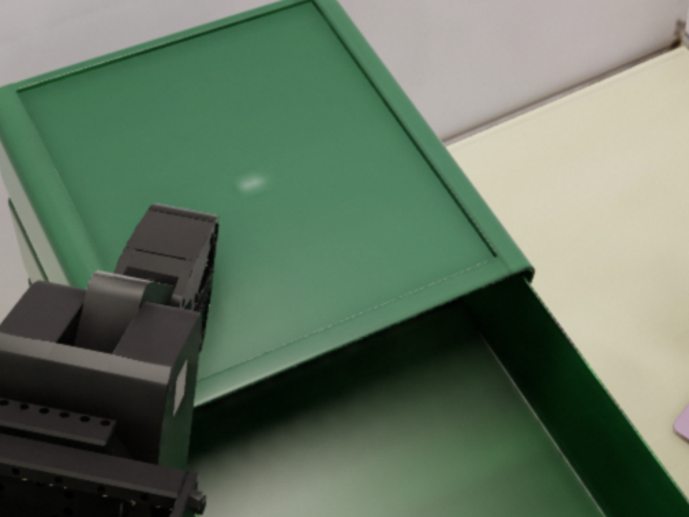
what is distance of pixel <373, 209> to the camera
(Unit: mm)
approx. 531 millimetres
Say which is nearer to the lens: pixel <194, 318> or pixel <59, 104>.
pixel <194, 318>
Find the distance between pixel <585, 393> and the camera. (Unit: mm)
approx. 510 millimetres
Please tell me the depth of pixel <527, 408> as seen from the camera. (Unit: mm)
approx. 554 millimetres
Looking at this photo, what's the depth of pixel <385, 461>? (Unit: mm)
approx. 533 millimetres
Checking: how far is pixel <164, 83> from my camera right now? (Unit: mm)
approx. 565 millimetres
